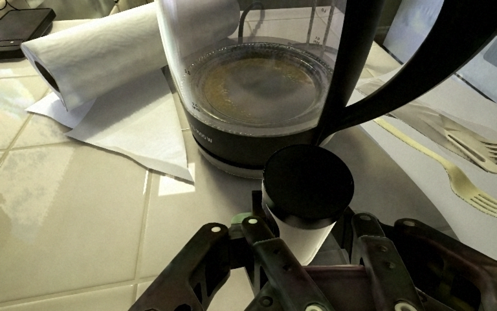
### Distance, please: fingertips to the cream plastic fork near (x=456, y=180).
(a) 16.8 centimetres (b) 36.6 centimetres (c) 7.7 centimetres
a

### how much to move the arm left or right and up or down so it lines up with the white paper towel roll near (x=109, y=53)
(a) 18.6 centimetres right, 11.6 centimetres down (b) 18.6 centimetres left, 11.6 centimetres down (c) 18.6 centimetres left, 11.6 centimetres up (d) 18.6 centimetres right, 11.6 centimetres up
c

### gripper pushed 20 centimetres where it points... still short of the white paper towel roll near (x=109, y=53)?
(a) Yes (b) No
b

